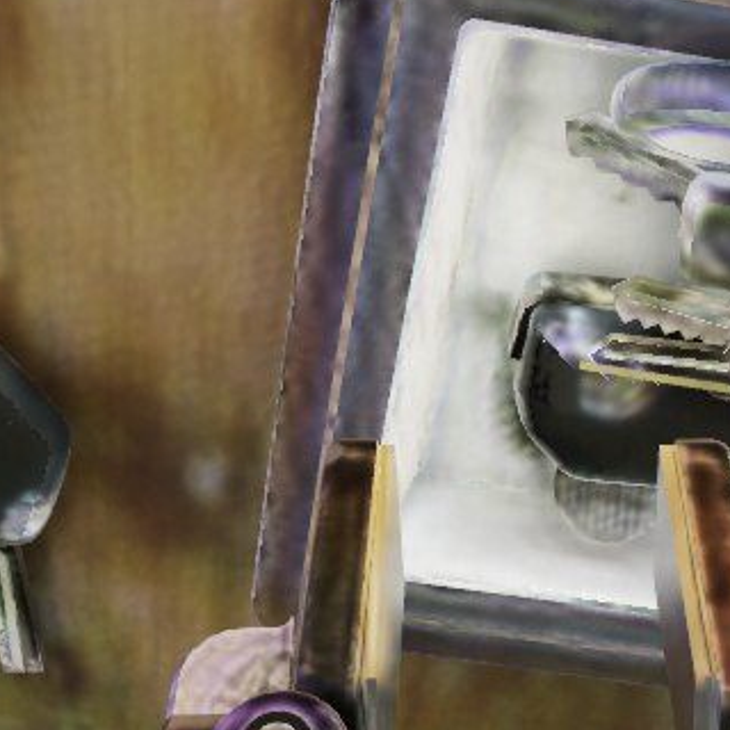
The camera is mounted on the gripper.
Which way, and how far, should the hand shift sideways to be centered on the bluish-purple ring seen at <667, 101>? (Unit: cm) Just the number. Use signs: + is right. +2.0
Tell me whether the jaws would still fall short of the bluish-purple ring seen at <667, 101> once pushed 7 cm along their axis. No.
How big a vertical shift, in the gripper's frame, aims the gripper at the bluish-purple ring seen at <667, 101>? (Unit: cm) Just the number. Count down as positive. -3.0
